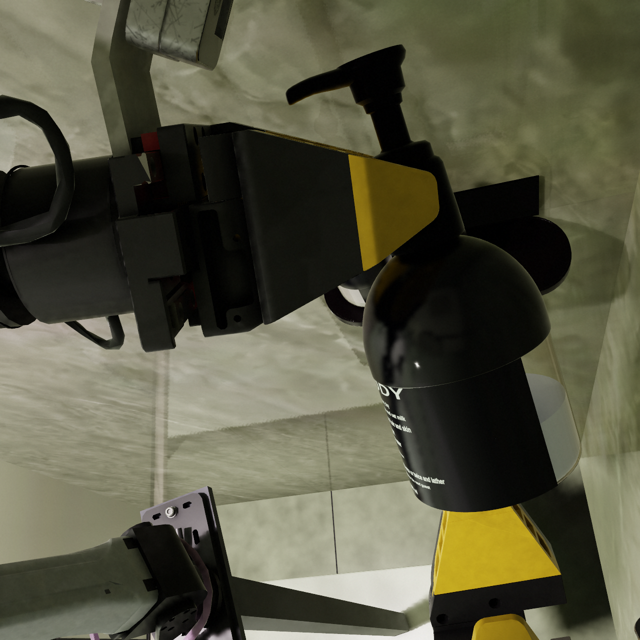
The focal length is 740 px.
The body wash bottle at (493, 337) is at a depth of 24.1 centimetres.
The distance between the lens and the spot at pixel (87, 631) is 57.0 centimetres.
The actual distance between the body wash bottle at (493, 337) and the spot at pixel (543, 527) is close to 175.4 centimetres.
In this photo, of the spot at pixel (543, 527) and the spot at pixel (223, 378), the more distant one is the spot at pixel (543, 527).
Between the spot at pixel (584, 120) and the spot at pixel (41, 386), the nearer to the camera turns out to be the spot at pixel (584, 120).
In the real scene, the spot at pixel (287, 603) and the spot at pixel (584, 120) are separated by 68.0 centimetres, point to point.
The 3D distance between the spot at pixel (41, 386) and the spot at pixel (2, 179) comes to 96.1 centimetres.
